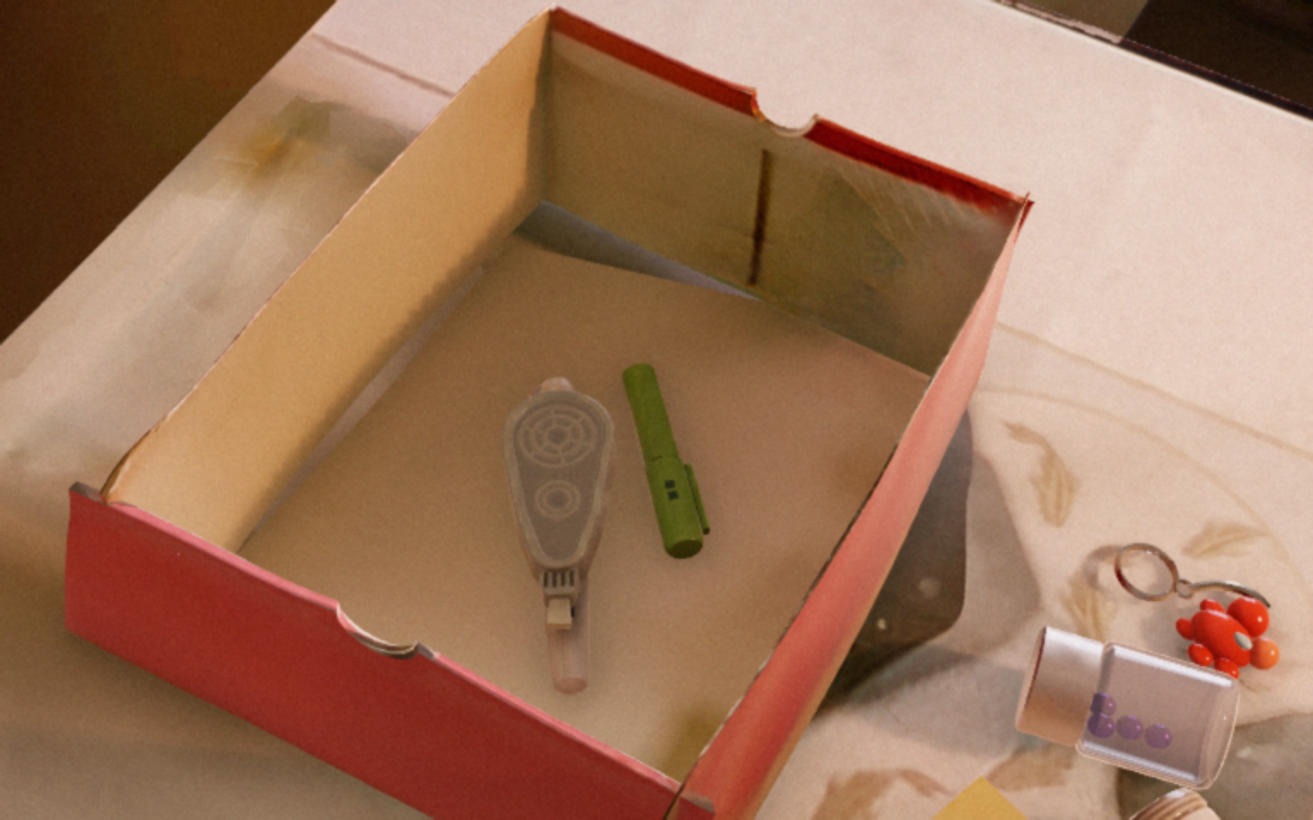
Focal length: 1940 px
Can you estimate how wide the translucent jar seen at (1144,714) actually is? From the image, the width of the translucent jar seen at (1144,714) is estimated at 4.6 cm.
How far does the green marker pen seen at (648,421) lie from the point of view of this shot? The photo places the green marker pen seen at (648,421) at a depth of 73.7 cm.
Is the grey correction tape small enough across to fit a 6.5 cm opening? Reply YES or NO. YES
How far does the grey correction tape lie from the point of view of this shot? The depth of the grey correction tape is 67.8 cm.
